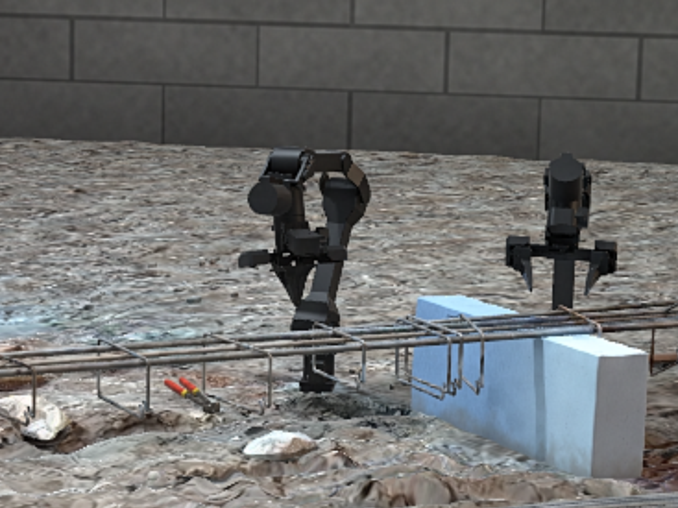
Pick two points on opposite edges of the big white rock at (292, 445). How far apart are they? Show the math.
Actual size ≈ 11.7 cm
Opposite edges: (248, 445), (319, 445)
Size in pixels = 319 - 248 = 71 px
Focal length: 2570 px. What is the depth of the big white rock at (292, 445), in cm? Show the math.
Distance from the camera = focal length * actual size / size in pixels = 2570 * 11.7 / 71 = 423.5 cm
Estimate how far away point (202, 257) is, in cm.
624.0
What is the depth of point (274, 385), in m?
4.735
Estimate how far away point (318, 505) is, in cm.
394.6
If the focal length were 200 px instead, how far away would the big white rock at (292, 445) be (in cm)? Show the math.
Distance from the camera = focal length * actual size / size in pixels = 200 * 11.7 / 71 = 33.0 cm
